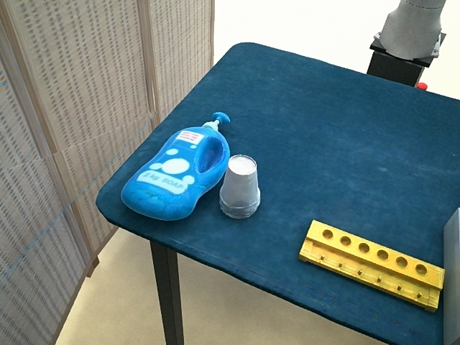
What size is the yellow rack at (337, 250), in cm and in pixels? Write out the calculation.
Actual size ≈ 22.4 cm
Edge pixels: (304, 240), (439, 291)
Apparent size = √((439 − 304)² + (291 − 240)²) = 144 px
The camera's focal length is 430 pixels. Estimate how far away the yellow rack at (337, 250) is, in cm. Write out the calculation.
Depth = focal length × actual size / apparent size = 430 × 22.4 / 144 = 66.9 cm
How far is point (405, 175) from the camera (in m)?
0.871
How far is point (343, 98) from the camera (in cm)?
104.6
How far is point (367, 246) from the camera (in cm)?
72.4
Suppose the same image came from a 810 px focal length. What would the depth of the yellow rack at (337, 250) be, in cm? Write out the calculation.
Depth = focal length × actual size / apparent size = 810 × 22.4 / 144 = 126.0 cm
